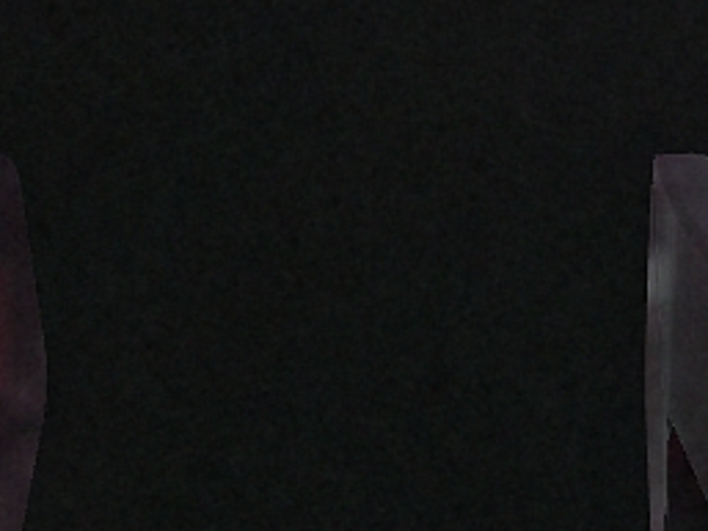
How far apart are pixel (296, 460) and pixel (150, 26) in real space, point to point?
4cm
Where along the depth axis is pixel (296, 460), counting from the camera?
16cm
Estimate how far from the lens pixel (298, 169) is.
16cm
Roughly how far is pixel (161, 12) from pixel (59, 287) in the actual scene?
2cm
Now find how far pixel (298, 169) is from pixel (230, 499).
3cm
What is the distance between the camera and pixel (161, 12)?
15cm
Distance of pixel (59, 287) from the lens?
16cm
